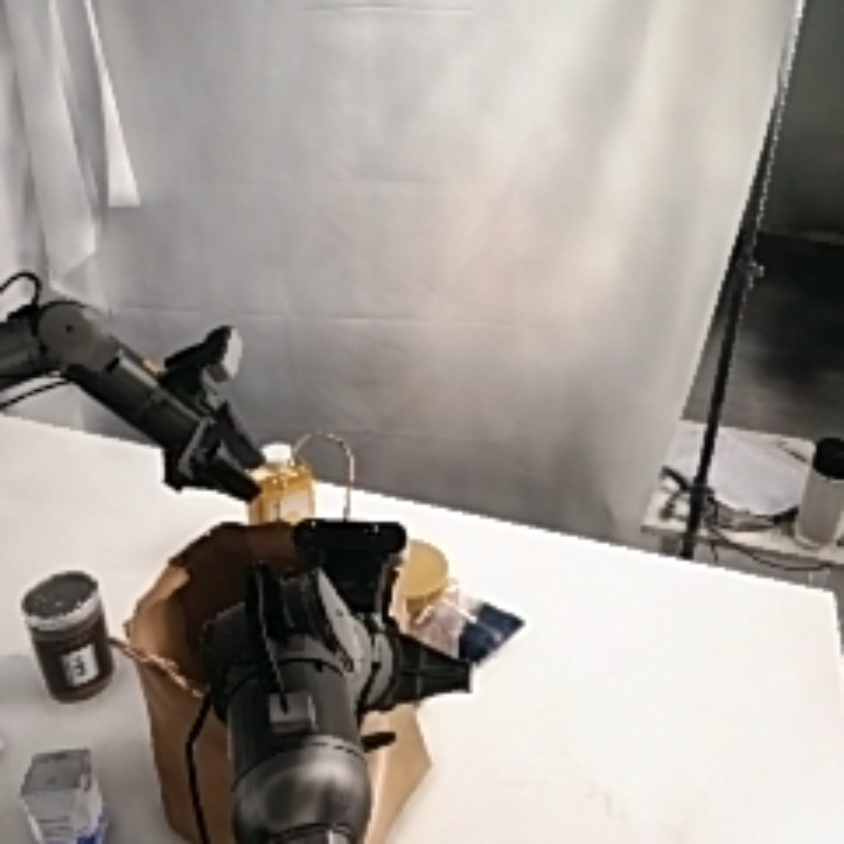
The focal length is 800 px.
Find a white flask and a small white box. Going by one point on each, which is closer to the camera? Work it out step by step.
White flask: at (838, 464), depth ≈ 129.3 cm
Small white box: at (68, 831), depth ≈ 69.1 cm
Comparison: 69.1 < 129.3
Answer: small white box
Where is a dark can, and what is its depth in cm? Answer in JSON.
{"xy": [68, 667], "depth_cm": 84.7}
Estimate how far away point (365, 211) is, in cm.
141.4
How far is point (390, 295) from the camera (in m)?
1.456
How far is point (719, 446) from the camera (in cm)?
157.3
